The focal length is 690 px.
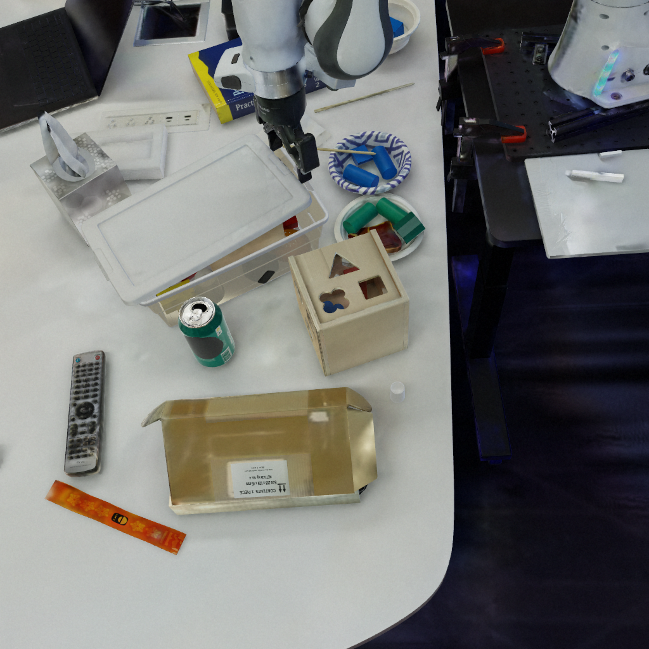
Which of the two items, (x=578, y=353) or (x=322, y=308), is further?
(x=578, y=353)

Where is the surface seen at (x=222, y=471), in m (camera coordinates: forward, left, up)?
(0.927, 0.137, -0.197)

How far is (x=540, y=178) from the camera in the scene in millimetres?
1032

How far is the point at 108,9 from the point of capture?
1.396 metres

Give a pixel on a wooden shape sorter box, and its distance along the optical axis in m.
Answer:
[344,343], 0.999 m

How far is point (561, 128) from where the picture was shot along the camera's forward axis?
1041 millimetres

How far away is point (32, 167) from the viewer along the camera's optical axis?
1177mm

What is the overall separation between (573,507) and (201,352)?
1.082 meters

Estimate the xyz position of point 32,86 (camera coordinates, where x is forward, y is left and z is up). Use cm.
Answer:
(146.7, 62.3, 50.7)

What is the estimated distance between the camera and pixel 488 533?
1.653 metres

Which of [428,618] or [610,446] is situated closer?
[428,618]

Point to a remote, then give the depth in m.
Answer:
(80, 442), 1.020 m

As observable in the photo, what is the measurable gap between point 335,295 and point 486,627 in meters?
0.909

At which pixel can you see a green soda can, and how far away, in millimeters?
[207, 348], 1033 millimeters

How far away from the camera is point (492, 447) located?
167.3 centimetres

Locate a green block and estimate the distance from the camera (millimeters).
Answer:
(409,224), 1146 millimeters

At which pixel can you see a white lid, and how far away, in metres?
[237,187], 1.118 metres

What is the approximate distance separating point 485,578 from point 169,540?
0.923 m

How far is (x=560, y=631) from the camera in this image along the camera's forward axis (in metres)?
1.531

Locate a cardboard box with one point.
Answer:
(239, 437)

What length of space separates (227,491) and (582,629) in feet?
3.370

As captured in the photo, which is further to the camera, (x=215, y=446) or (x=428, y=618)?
(x=428, y=618)

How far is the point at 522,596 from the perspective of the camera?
157.5 centimetres
